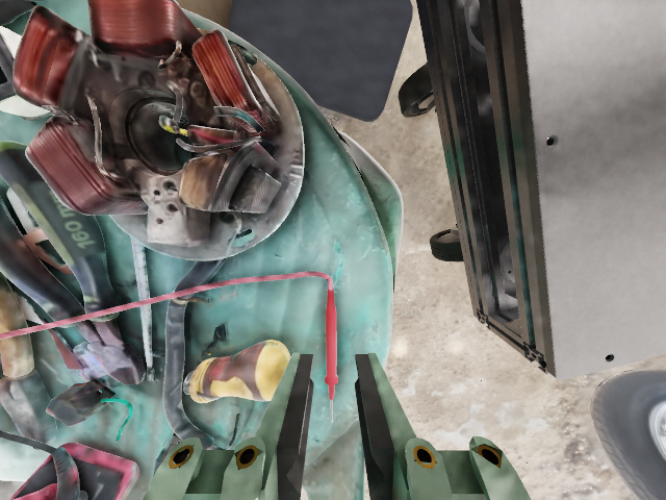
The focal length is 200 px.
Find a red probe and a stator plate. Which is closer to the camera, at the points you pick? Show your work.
Red probe: at (330, 333), depth ~ 13.5 cm
Stator plate: at (120, 92), depth ~ 8.1 cm
Depths: 8.1 < 13.5
Closer to the camera: stator plate
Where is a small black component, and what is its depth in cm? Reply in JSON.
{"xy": [84, 406], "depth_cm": 14.3}
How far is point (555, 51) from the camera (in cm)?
16.0
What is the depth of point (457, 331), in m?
0.634
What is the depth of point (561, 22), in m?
0.156
